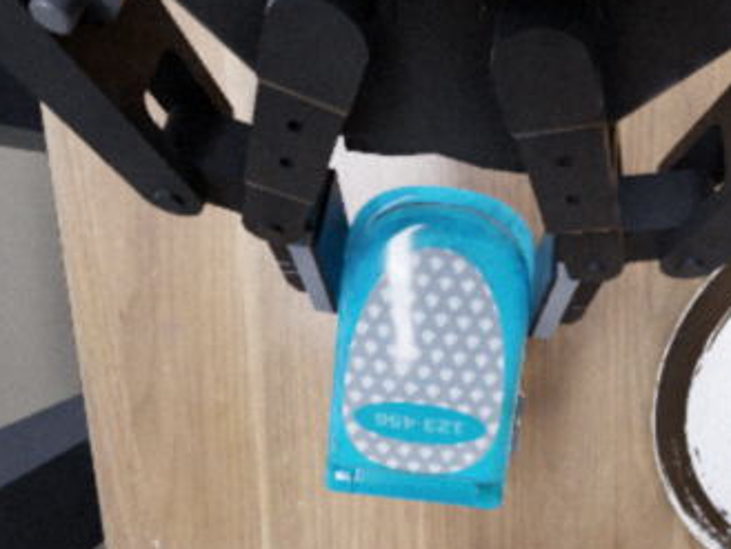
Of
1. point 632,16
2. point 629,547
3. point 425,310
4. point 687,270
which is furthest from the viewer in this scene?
point 629,547

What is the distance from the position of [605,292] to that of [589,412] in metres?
0.078

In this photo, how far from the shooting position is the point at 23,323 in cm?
141.2

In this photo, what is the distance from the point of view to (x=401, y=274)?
5.70 inches

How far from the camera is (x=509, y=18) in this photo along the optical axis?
66 mm

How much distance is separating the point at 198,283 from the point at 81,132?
0.276 metres

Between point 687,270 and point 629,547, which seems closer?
point 687,270

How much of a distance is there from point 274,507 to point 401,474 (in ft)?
0.865

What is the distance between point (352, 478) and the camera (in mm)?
155

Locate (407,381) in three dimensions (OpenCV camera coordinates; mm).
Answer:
(13, 28, 144)

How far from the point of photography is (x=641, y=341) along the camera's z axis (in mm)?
327

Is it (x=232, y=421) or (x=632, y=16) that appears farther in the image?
(x=232, y=421)

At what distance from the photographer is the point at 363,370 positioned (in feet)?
0.485

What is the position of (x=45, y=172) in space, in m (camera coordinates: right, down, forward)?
(-0.624, -0.190, 1.365)

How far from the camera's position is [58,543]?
0.705 m

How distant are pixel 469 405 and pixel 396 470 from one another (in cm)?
2.7

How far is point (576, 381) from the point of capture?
337mm
